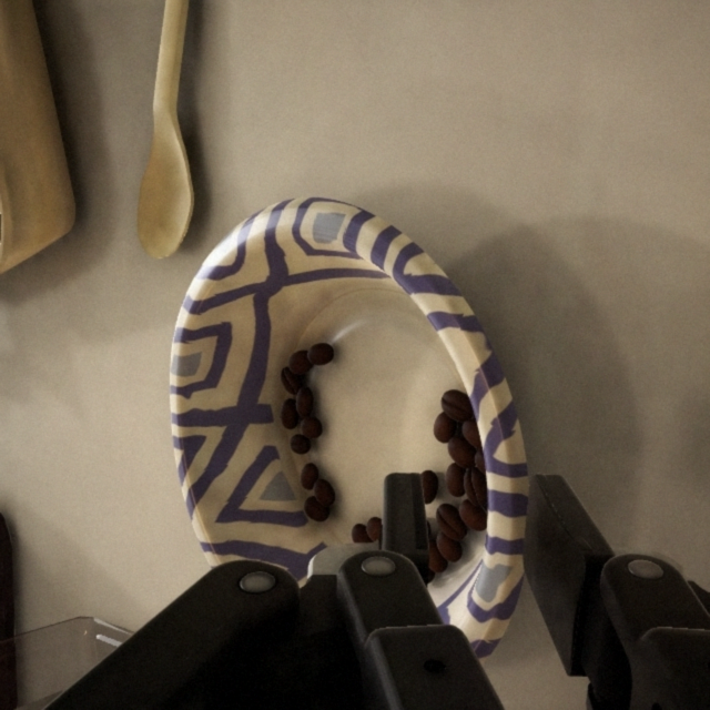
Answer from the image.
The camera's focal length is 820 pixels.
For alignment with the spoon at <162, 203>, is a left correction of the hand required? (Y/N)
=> Y.
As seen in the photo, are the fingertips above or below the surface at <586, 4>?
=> In the photo, the fingertips are below the surface at <586, 4>.
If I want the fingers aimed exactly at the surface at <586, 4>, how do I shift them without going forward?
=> Just 3.6 cm right and 10.7 cm up.
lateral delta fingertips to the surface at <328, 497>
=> My estimate is 2.8 cm left.
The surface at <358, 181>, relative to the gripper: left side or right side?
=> Easy: left.
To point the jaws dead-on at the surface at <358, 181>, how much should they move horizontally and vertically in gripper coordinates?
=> You'd move 1.7 cm left and 6.3 cm up.
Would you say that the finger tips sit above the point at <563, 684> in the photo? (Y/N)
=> Y.
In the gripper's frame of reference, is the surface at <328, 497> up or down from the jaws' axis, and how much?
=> It's 4.6 cm down in the gripper's frame.
